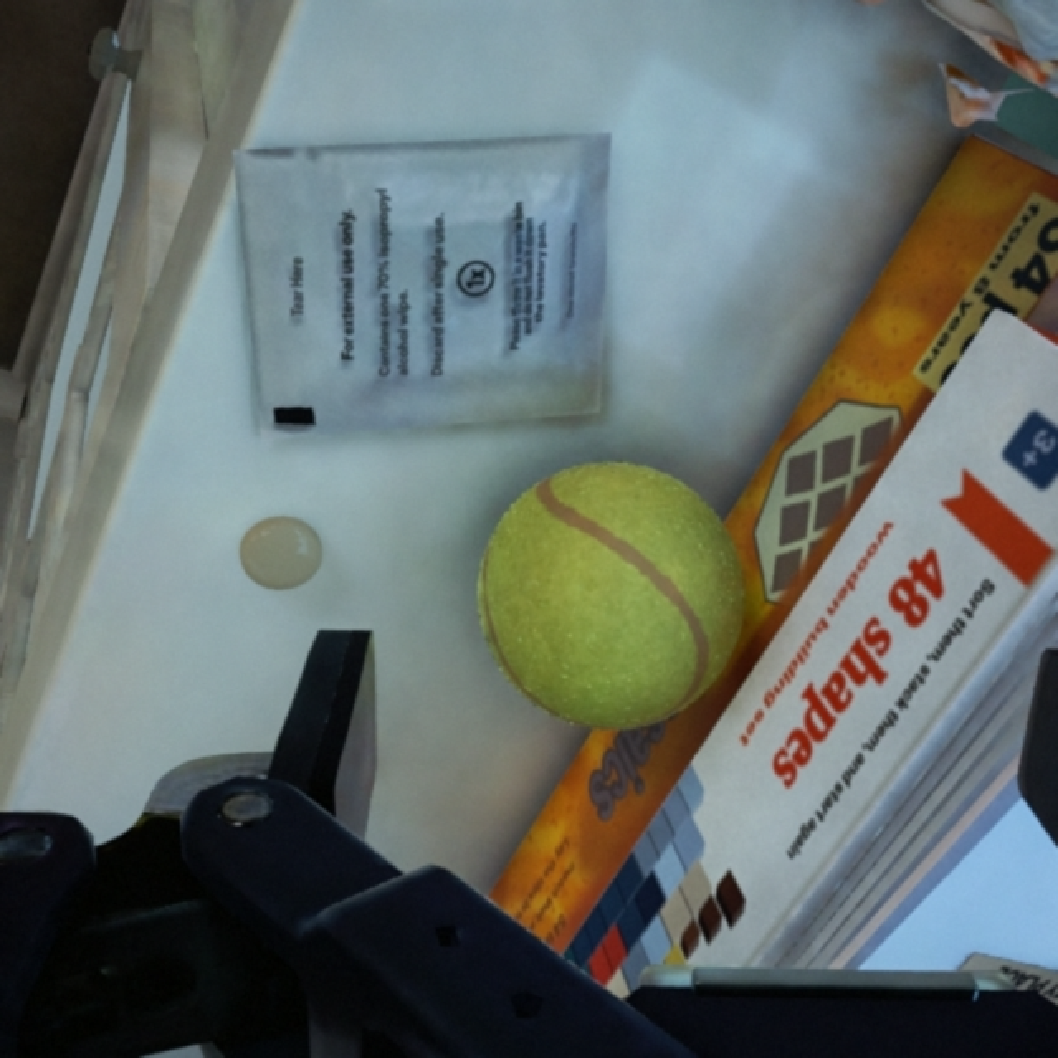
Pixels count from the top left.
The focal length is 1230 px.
- Tell me the width of the small flat packet at (x=516, y=328) in the real world. Use meters. Digits only.
= 0.080
- would the glossy beige disc at (x=271, y=543) be more than 0.031 m across
Yes or no?
= No.
- The yellow tennis ball at (x=592, y=589) less wide than 0.11 m? Yes or no?
= Yes.
- From this vantage point, how far off is the glossy beige disc at (x=271, y=543) (meters)? Digits only.
= 0.290
